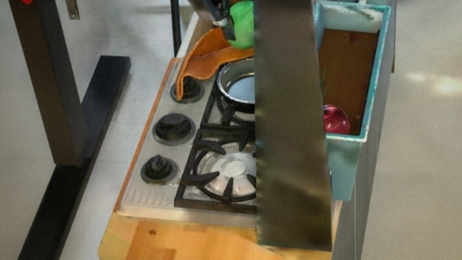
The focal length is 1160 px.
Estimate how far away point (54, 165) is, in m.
2.383
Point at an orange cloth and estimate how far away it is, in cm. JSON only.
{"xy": [213, 40], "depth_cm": 169.8}
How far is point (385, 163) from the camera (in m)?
2.362
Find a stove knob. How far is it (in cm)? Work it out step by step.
Location: (175, 129)
Edges: (155, 127), (191, 127)
Size in the image = 191 - 155 = 36 px
True size ≈ 4.9 cm
Distance = focal length · true size / size in the image = 1160 · 4.9 / 36 = 157.9 cm
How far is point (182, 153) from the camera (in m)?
1.562
